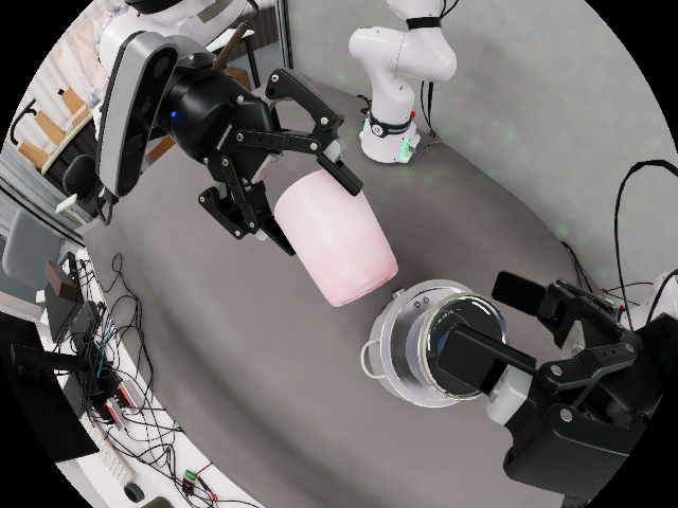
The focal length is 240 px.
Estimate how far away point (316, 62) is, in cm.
84.1
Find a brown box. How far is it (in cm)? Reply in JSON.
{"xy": [69, 292], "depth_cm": 45.0}
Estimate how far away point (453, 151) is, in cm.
74.8
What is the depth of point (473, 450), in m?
0.41
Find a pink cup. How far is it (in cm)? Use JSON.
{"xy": [340, 252], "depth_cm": 15.5}
